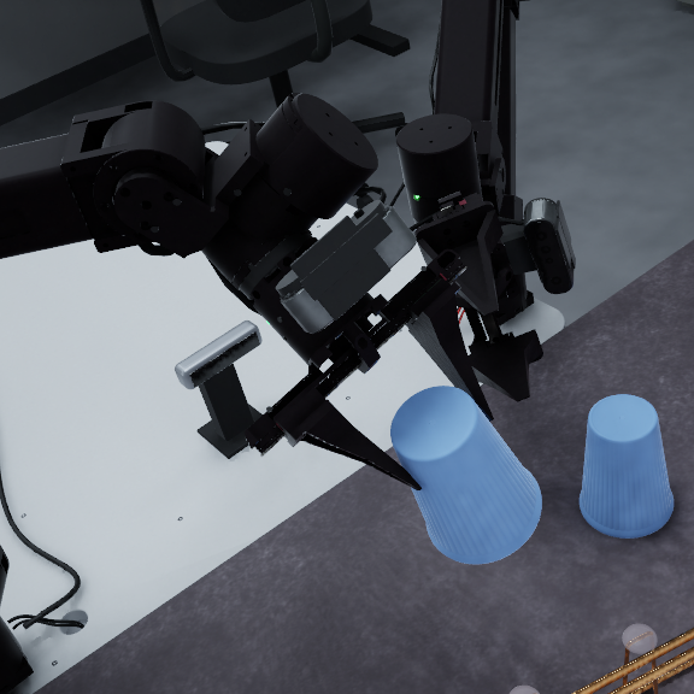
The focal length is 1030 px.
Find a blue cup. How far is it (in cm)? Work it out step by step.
Position in the image: (624, 443)
Edges: (626, 394), (626, 538)
Apparent size = 538 − 394 = 144 px
Physical size ≈ 12.3 cm
Distance from the camera = focal length × physical size / apparent size = 1030 × 12.3 / 144 = 88.0 cm
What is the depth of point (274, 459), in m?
1.018
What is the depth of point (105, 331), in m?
1.231
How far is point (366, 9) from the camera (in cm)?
254.4
